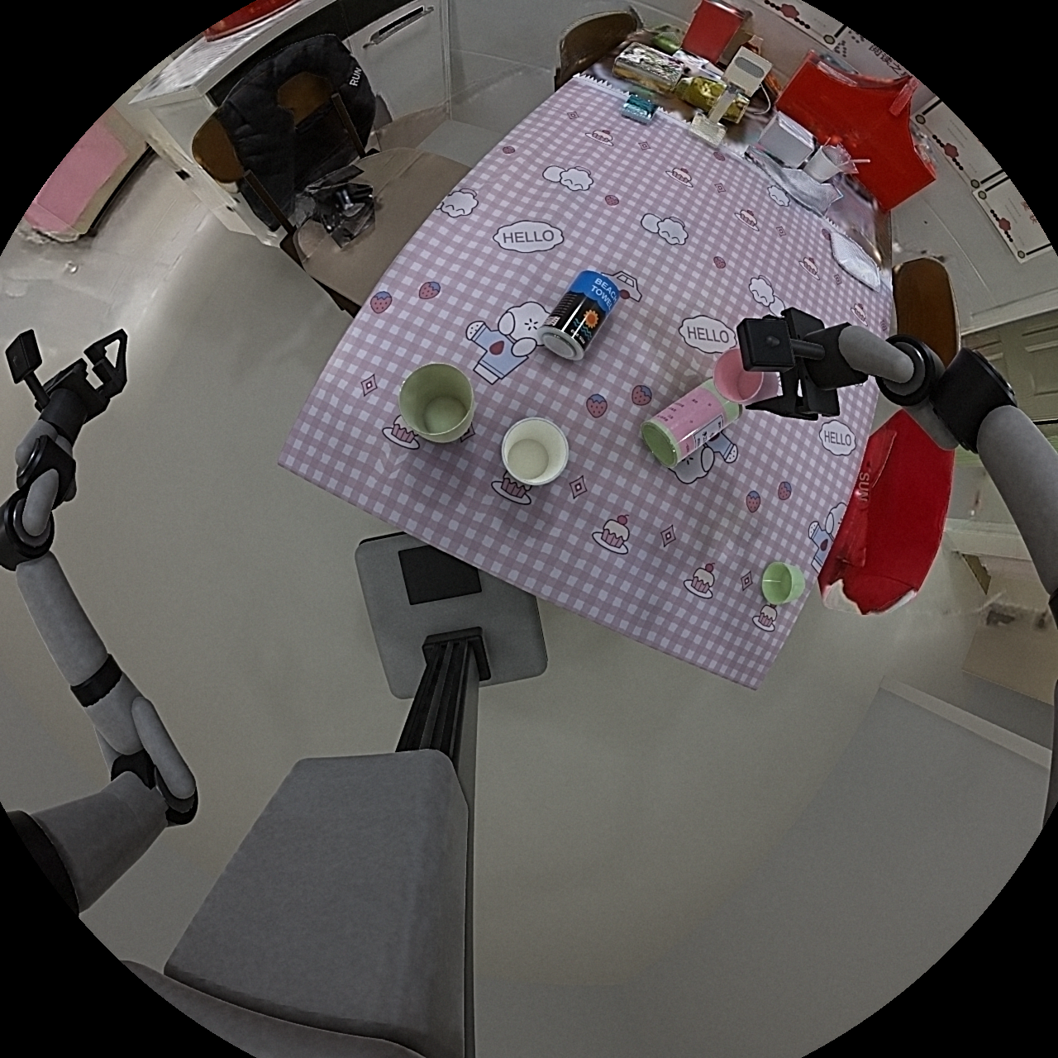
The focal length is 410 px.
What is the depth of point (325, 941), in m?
0.118
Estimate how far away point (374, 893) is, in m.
0.158
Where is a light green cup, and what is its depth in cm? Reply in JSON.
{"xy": [779, 580], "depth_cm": 57.4}
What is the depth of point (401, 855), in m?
0.194
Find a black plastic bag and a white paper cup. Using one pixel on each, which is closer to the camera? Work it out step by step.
Black plastic bag: at (340, 213), depth: about 67.2 cm
White paper cup: at (534, 451), depth: about 52.1 cm
Comparison: 52.1 < 67.2
Closer: white paper cup
